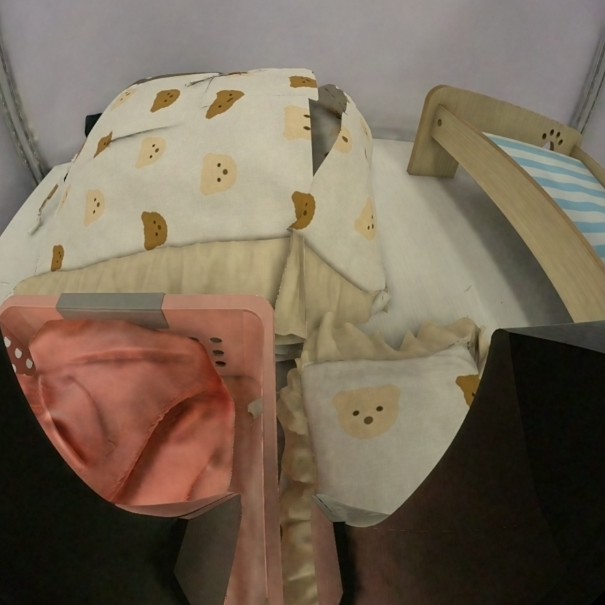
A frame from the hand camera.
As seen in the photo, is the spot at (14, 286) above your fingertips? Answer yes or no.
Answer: yes
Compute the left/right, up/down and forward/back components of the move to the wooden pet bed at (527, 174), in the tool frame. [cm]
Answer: right: 23.1 centimeters / up: 16.2 centimeters / forward: 14.5 centimeters
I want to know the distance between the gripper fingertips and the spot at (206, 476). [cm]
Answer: 6.4 centimeters
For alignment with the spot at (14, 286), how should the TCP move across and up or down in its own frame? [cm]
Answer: left: 34.1 centimeters / up: 4.8 centimeters
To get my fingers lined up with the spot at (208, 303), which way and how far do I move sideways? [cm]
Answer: left: 4.0 centimeters
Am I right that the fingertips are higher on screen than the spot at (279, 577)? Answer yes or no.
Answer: yes
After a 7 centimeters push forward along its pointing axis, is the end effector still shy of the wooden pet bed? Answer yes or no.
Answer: yes
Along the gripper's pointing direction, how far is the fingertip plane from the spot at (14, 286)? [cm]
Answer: 18.2 centimeters
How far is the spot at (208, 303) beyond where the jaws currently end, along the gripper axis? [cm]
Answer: 7.9 centimeters
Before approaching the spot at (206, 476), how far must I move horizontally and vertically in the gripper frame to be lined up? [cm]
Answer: left: 3.9 centimeters / down: 3.2 centimeters
